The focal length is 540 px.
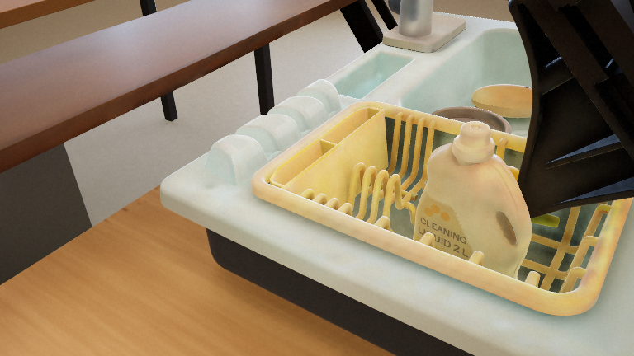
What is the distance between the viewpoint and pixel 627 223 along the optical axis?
0.885 feet

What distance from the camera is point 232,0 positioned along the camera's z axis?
0.590m

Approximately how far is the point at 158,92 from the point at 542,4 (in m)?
0.294

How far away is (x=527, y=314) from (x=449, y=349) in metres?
0.056

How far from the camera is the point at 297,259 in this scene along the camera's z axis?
26.1cm

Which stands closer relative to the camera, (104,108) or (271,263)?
(271,263)

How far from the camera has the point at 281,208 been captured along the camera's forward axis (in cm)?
29.0

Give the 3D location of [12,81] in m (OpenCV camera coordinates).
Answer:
(-0.238, -0.076, 0.420)

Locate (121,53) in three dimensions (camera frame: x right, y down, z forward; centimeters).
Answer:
(-16.9, -10.8, 46.4)

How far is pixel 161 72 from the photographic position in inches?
16.67

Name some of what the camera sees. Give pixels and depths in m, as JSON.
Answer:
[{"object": "yellow dish rack", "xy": [311, 174], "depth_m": 0.311}]

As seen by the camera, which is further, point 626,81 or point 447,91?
point 447,91

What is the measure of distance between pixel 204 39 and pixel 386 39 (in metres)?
0.165

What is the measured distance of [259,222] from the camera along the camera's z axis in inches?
11.06

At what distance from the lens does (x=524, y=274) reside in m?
0.317

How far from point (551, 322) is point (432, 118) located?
16.9 cm

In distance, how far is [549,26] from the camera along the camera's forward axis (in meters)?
0.218

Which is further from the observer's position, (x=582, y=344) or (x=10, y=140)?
(x=10, y=140)
